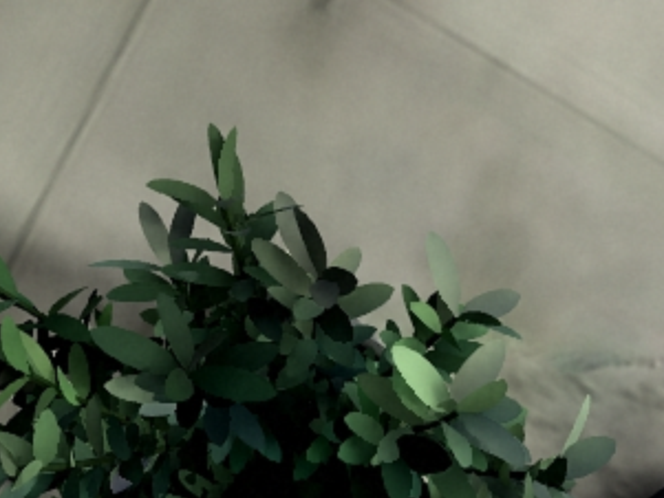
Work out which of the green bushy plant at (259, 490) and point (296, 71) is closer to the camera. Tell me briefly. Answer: Looks like the green bushy plant at (259, 490).
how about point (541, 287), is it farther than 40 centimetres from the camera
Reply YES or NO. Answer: NO
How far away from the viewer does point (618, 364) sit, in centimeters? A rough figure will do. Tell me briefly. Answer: 28 centimetres.
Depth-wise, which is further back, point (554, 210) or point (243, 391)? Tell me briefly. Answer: I'd go with point (554, 210).
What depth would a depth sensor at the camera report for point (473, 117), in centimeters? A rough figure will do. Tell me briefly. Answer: About 26 centimetres.
